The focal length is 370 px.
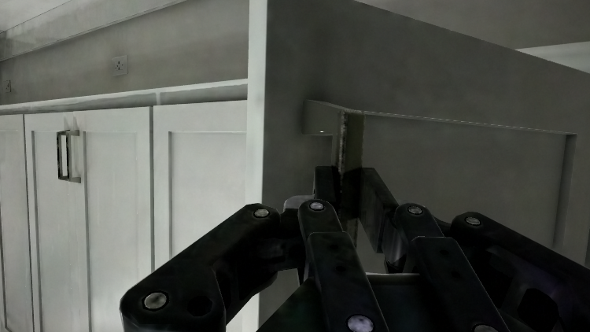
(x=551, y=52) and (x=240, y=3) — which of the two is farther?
(x=240, y=3)

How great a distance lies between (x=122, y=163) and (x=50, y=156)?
44.4 centimetres

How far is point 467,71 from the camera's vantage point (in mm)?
252

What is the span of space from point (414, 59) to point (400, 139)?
0.156ft

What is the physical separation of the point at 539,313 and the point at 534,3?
738 millimetres

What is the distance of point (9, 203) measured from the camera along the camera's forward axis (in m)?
1.43

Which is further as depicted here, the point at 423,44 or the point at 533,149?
the point at 533,149

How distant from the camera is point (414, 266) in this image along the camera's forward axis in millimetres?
103

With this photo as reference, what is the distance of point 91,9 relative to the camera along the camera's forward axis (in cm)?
156.7

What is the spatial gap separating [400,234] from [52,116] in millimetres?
1300

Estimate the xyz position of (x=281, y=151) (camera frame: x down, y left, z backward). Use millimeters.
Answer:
(-7, 7, -178)

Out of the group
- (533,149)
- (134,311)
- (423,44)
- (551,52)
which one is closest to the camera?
(134,311)

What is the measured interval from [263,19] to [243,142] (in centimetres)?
50.6

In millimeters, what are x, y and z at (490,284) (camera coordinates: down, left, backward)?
(40, -66, -125)

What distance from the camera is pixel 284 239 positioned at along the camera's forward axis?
12.1cm

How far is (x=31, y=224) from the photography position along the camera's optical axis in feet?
4.22

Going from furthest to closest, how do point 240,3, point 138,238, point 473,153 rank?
point 240,3 → point 138,238 → point 473,153

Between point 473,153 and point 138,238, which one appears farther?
point 138,238

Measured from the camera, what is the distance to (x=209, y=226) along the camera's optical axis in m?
0.73

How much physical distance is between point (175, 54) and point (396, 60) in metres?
1.20

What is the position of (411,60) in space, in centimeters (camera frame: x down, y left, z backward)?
(-6.1, -6.7, -22.2)

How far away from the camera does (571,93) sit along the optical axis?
333mm

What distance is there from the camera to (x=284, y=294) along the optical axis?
0.607 ft
